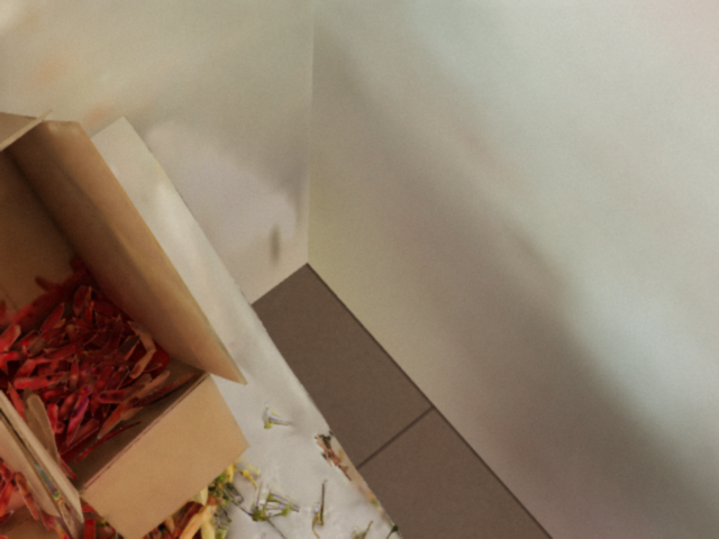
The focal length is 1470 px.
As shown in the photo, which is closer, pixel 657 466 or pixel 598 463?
pixel 657 466

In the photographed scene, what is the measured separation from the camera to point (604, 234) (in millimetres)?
1365

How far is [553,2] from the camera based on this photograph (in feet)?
3.890

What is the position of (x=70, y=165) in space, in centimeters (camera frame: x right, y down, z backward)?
(-22.9, -8.2, -116.0)

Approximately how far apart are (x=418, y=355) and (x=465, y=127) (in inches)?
25.78

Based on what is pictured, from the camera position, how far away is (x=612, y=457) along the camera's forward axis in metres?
1.701

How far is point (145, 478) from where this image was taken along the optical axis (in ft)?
4.017

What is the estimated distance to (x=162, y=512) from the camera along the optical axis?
124.3 cm

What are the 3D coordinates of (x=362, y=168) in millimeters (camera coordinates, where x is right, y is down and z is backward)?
(3, -122, -1787)

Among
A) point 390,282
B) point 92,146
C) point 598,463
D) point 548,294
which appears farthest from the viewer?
point 390,282

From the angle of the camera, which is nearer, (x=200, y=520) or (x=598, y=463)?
(x=200, y=520)

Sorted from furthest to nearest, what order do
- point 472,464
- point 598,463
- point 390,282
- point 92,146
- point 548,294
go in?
point 472,464, point 390,282, point 598,463, point 548,294, point 92,146

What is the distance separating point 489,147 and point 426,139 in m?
0.131

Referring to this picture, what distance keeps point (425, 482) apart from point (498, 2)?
39.58 inches

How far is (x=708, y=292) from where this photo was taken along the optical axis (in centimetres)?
127.3

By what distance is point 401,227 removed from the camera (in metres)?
1.802

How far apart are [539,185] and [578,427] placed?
0.423m

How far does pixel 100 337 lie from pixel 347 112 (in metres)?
0.516

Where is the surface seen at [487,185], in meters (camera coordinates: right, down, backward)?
(0.132, -0.086, -1.516)

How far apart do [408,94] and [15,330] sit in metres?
0.485

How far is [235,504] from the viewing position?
1.334 m

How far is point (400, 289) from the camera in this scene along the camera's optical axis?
1.953m
